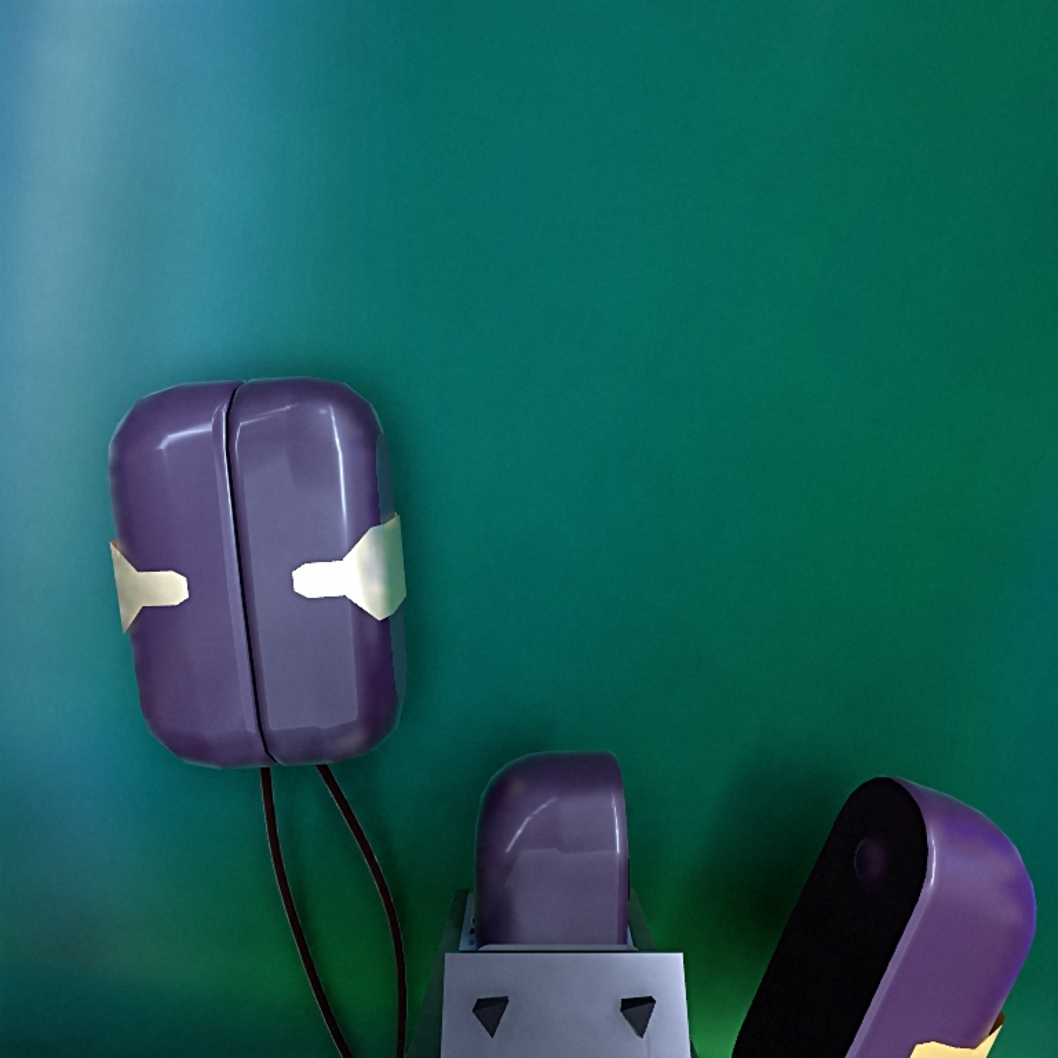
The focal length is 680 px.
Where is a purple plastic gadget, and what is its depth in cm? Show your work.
Pixel: (544, 814)
Opposite edges: (474, 852), (627, 846)
Apparent size = sqrt((627 - 474)^2 + (852 - 846)^2) = 153 px
Real size ≈ 3.2 cm
Distance = focal length * real size / apparent size = 680 * 3.2 / 153 = 14.2 cm
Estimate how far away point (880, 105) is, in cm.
18.1
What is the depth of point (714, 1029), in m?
0.22
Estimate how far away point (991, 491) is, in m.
0.20
